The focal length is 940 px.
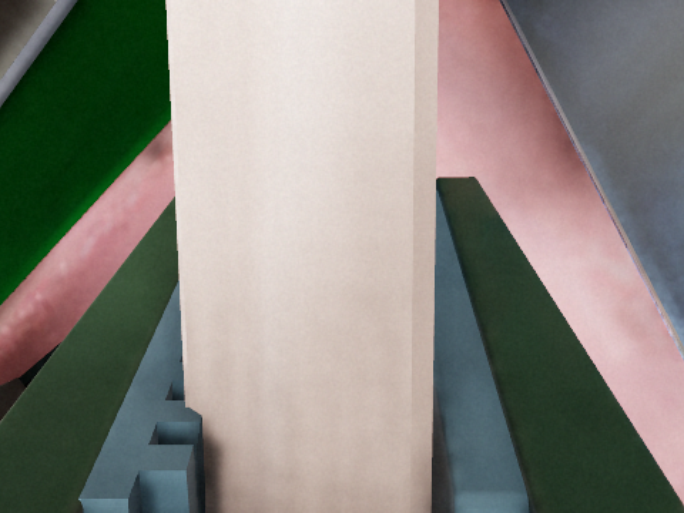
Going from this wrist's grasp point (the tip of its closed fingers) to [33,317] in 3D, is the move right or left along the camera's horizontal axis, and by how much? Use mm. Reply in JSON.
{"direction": "left", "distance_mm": 185}

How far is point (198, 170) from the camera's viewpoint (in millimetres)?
41

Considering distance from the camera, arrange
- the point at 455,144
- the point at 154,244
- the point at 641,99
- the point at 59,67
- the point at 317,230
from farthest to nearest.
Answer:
1. the point at 59,67
2. the point at 455,144
3. the point at 641,99
4. the point at 154,244
5. the point at 317,230

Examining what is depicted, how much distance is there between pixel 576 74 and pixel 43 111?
0.342 m

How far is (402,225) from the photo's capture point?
39 mm

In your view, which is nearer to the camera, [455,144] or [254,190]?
[254,190]

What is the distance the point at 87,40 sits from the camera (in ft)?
1.735

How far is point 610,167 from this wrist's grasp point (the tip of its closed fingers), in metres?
0.259

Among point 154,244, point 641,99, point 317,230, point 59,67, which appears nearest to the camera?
point 317,230

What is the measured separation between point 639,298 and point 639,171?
13.0 cm

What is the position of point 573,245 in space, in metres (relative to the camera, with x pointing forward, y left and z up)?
(0.442, -0.108, 0.005)

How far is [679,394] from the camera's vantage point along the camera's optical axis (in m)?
0.438

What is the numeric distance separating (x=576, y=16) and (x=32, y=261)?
1.250 feet

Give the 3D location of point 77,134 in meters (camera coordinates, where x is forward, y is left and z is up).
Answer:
(0.544, 0.153, 0.070)

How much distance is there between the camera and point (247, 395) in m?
0.041

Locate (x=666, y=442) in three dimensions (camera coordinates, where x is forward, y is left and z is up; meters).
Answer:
(0.445, -0.152, -0.087)

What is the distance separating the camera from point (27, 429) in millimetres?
43

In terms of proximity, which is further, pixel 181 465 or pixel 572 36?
pixel 572 36

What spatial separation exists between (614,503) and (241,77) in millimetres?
23

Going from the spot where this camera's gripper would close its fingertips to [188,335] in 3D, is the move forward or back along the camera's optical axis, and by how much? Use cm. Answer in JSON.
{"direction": "back", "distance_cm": 4.1}

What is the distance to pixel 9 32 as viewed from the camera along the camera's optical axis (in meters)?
0.531

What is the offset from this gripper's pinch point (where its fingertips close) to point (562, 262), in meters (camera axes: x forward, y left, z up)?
(0.360, -0.105, 0.002)

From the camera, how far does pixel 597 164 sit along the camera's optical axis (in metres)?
0.325

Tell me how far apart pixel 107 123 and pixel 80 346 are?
506 millimetres

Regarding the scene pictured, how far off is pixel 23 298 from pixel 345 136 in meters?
0.565

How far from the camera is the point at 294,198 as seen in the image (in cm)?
3.9

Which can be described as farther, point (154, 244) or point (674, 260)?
point (674, 260)
